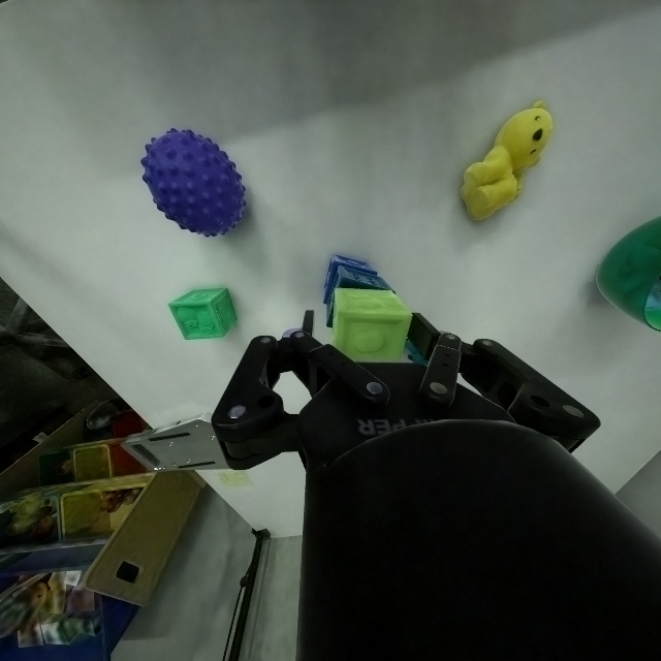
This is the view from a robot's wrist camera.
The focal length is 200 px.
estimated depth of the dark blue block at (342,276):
7.3 in
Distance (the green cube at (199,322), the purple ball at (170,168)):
6.4 in
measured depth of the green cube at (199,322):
10.4 in
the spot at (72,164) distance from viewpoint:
8.8 in
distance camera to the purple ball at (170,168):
6.3 in
